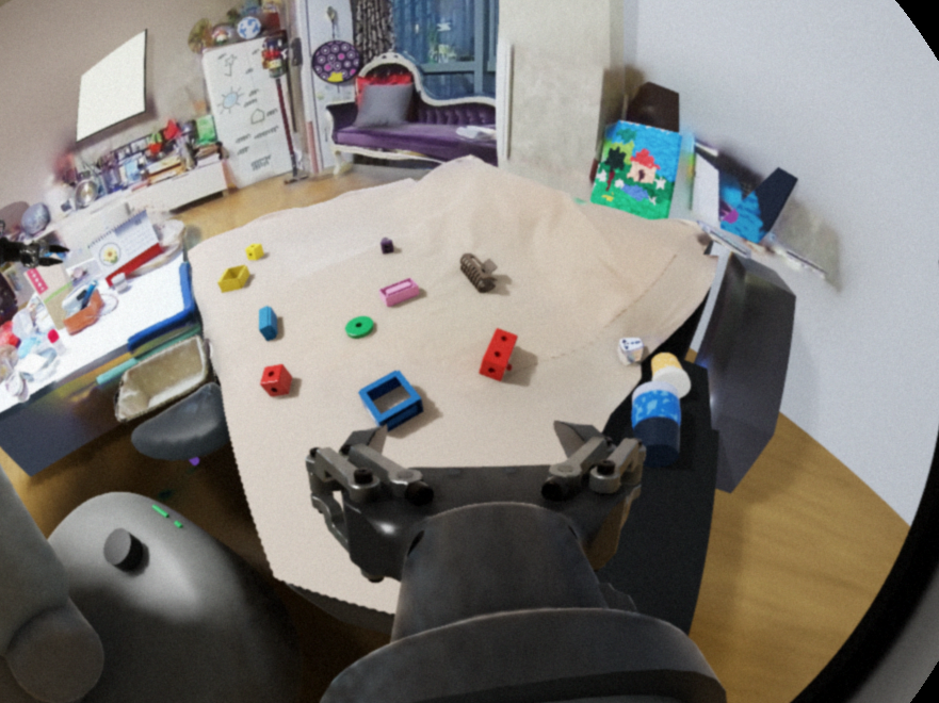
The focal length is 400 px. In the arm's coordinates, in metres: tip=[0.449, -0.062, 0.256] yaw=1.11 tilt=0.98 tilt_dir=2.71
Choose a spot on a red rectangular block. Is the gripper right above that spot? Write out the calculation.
Red rectangular block: pixel (497, 363)
Spot straight below the gripper: (475, 558)
Error right in the picture ≈ 0.044 m
Error up in the picture ≈ 0.249 m
Picture right, in the arm's axes = (cos(yaw), sin(yaw)) = (cos(1.11), sin(1.11)) = (0.445, 0.896)
Picture up, in the arm's axes = (-sin(yaw), cos(yaw)) = (-0.896, 0.445)
Move = error right × picture right + error up × picture up = 0.044 × (0.445, 0.896) + 0.249 × (-0.896, 0.445) = (-0.204, 0.150) m
Goal = tip + move = (0.449, -0.062) + (-0.204, 0.150) = (0.245, 0.088) m
Length of the move = √((-0.204)² + 0.150²) = 0.253 m
Lined up (within 0.02 m)? 0.253 ≥ 0.02, so no
